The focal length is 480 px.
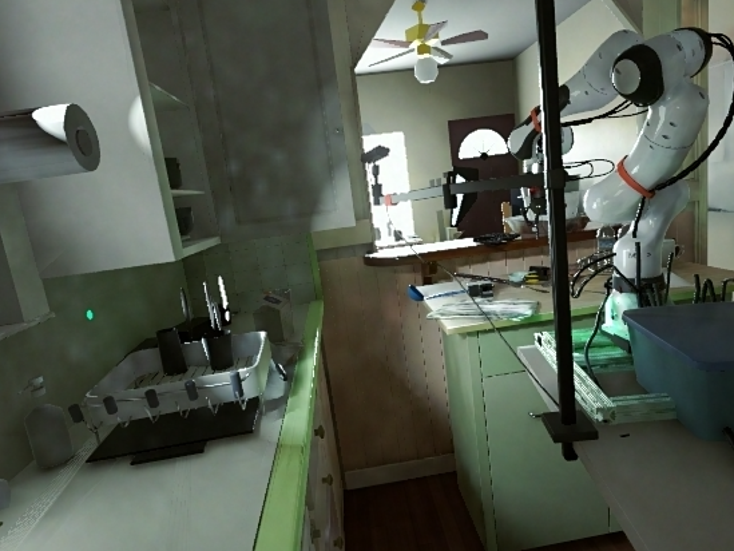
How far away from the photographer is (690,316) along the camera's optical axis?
3.173 ft

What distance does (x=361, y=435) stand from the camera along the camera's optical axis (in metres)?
2.218

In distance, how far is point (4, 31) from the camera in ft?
3.261

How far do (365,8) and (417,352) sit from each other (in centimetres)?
143.7

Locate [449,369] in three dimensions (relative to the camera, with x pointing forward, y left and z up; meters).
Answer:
(1.814, -0.315, -0.358)

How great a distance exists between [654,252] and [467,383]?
67.6cm

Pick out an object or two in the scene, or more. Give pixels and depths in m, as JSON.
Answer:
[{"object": "soap dispenser", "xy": [52, 451], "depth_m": 0.932}, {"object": "dish rack", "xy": [191, 393], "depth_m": 0.916}]

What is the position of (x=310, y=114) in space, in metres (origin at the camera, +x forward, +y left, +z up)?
(1.477, 0.167, 0.483)

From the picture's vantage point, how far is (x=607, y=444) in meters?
0.830

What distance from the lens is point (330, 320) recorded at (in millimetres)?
2123

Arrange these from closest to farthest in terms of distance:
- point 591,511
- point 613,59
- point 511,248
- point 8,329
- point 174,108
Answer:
point 8,329, point 613,59, point 174,108, point 591,511, point 511,248

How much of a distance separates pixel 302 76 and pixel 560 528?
167.8 centimetres

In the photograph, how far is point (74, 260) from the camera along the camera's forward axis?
107.2 cm

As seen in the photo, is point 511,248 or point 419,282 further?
point 419,282

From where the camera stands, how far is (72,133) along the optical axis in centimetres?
89.8

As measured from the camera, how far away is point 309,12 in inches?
56.34

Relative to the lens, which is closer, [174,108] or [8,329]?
[8,329]

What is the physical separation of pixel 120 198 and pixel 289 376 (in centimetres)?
56.3
